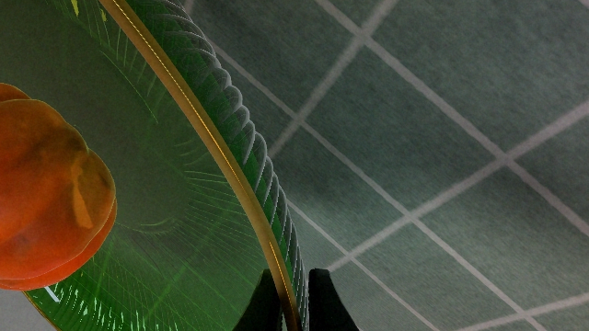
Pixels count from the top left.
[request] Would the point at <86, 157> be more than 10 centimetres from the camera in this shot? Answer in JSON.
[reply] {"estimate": true}
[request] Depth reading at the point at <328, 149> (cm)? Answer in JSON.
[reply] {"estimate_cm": 15.3}
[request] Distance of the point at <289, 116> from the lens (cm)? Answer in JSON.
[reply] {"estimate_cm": 15.3}
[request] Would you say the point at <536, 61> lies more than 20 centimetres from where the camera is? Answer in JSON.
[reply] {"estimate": false}
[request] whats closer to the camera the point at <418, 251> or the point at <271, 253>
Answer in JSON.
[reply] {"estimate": "point at <271, 253>"}
